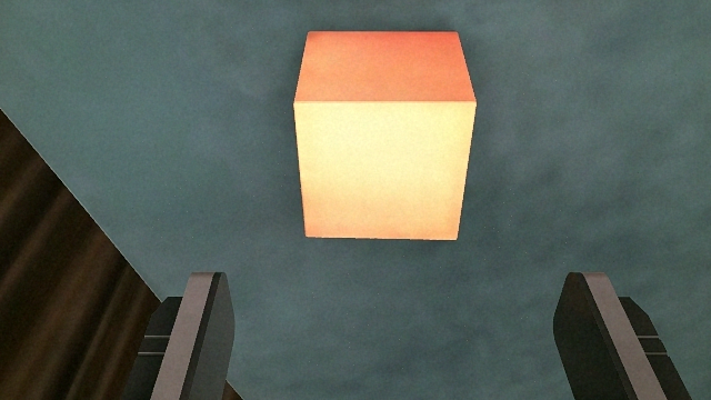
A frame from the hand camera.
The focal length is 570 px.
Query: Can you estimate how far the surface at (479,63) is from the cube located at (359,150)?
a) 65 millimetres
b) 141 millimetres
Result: a) 65 millimetres
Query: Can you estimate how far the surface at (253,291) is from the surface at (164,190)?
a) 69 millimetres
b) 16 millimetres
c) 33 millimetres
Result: a) 69 millimetres
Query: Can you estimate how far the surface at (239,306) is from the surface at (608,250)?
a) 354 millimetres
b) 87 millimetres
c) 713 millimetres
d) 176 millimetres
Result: d) 176 millimetres
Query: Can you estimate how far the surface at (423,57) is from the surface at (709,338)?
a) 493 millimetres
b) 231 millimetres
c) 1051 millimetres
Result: b) 231 millimetres
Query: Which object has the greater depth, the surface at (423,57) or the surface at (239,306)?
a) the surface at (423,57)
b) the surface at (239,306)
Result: b) the surface at (239,306)
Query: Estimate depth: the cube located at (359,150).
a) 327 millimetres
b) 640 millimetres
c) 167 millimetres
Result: c) 167 millimetres
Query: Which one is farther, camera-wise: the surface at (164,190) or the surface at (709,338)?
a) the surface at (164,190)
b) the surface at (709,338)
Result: b) the surface at (709,338)
